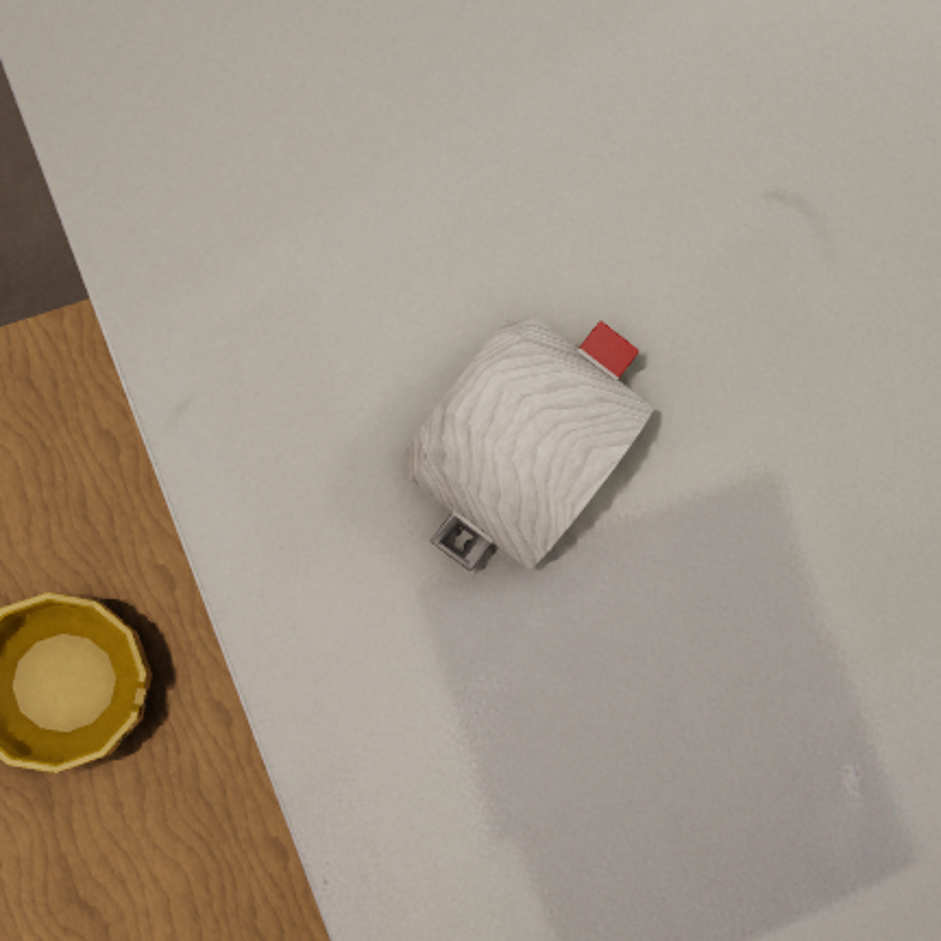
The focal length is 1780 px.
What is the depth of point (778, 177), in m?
0.761
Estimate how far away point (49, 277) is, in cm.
141.5
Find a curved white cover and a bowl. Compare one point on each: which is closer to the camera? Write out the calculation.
Curved white cover: at (521, 434), depth: about 67.3 cm
Bowl: at (14, 700), depth: about 74.5 cm
Depths: 67.3 < 74.5
Closer to the camera: curved white cover
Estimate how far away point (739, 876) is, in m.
0.720
